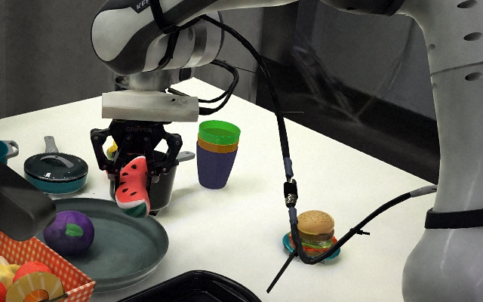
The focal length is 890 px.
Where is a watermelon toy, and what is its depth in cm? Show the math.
Location: (134, 204)
Edges: (117, 189), (145, 186)
Size in the image = √((145 - 117)² + (189 - 186)²) = 28 px
Real size ≈ 4.3 cm
Depth = focal length · real size / size in the image = 890 · 4.3 / 28 = 136.7 cm
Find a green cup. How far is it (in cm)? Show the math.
Location: (206, 133)
Edges: (198, 129), (239, 136)
Size in the image = √((239 - 198)² + (136 - 129)²) = 42 px
Real size ≈ 7.6 cm
Depth = focal length · real size / size in the image = 890 · 7.6 / 42 = 161.0 cm
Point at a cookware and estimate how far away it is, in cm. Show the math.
Location: (47, 162)
Edges: (24, 166), (88, 166)
Size in the image = 88 - 24 = 64 px
Real size ≈ 11.3 cm
Depth = focal length · real size / size in the image = 890 · 11.3 / 64 = 157.1 cm
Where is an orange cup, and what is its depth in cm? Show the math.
Location: (213, 149)
Edges: (197, 141), (236, 147)
Size in the image = √((236 - 197)² + (147 - 141)²) = 39 px
Real size ≈ 7.2 cm
Depth = focal length · real size / size in the image = 890 · 7.2 / 39 = 164.3 cm
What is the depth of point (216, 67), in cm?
302.0
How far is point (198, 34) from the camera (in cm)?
116.6
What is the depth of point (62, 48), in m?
2.51
